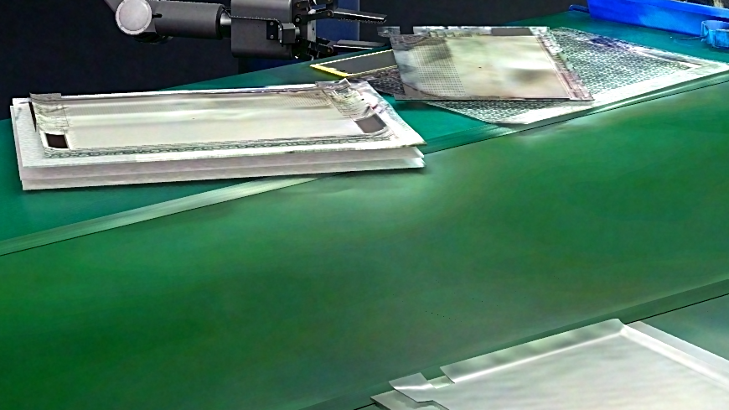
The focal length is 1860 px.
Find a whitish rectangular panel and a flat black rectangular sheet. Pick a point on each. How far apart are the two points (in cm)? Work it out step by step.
Whitish rectangular panel: pixel (524, 58), depth ≈ 231.8 cm
Flat black rectangular sheet: pixel (335, 65), depth ≈ 229.0 cm
Difference in the image plane ≈ 23.5 cm
Depth difference = 231.8 − 229.0 = 2.8 cm
Straight-line distance = √(difference in the image plane² + depth difference²) = √(23.5² + 2.8²) = 23.7 cm
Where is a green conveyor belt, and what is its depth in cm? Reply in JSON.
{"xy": [105, 376], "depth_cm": 140.8}
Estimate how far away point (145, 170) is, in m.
1.846
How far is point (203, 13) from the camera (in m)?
2.481
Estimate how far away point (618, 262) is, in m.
1.651
